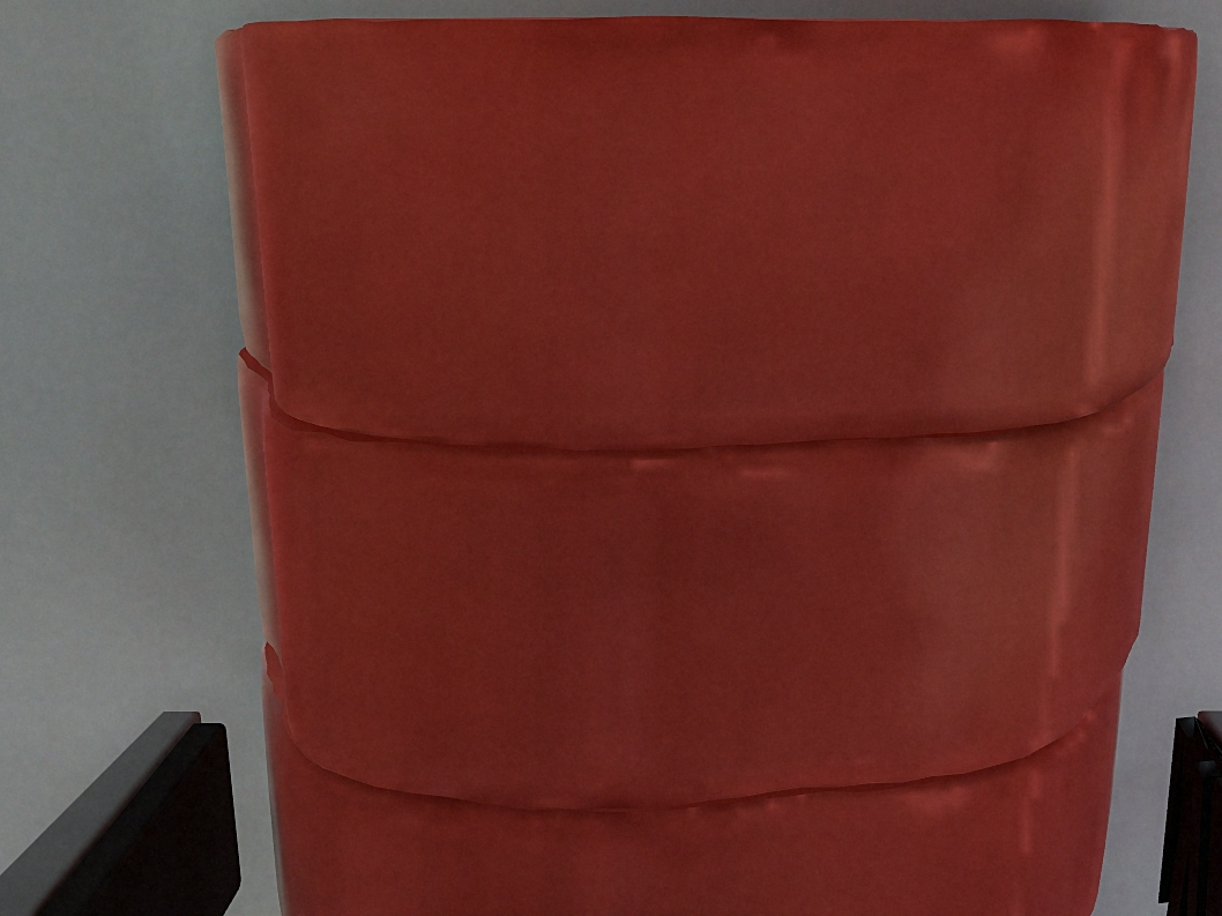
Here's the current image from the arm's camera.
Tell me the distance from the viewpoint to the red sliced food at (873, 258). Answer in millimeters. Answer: Roughly 102 mm.
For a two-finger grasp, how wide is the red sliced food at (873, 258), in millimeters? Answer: It's about 31 mm across.
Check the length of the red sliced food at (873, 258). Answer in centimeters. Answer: It's about 7.9 cm long.
